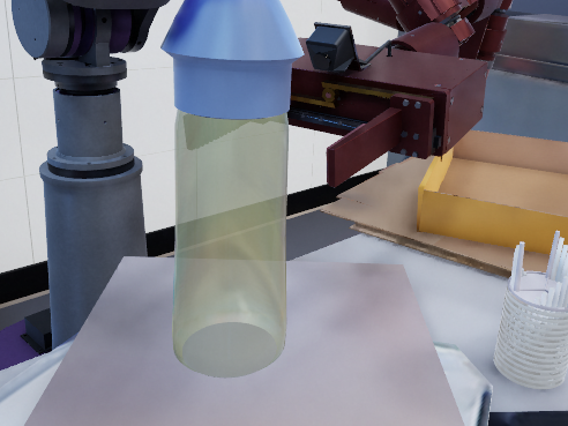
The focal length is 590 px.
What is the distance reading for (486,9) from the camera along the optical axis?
675 millimetres

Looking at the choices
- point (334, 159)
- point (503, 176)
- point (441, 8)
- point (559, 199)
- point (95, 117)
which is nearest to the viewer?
point (334, 159)

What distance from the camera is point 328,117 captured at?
1.322ft

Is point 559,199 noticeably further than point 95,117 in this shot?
No

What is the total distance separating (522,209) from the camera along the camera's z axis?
488 mm

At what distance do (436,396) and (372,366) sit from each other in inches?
1.67

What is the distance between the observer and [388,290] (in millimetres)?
443

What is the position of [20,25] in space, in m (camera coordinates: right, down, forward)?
(-0.393, -0.281, 0.914)

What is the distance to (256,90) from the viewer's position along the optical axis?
0.287 metres

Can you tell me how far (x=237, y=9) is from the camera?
0.274 metres

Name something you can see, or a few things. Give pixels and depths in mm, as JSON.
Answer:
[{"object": "white pizza saver", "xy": [527, 292], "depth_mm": 351}, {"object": "tall translucent bottle", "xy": [209, 309], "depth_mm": 328}, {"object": "pinkish-beige paper sheet", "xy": [121, 393], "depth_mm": 336}]

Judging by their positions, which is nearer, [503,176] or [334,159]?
[334,159]

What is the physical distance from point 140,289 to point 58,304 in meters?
0.692

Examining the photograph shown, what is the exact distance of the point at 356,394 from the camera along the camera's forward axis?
1.102ft

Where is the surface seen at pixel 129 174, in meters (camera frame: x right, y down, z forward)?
(-0.250, -0.064, 1.000)

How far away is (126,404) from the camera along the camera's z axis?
1.074 ft

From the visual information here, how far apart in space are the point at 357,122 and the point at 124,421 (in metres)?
0.222

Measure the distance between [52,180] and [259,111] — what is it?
764 millimetres
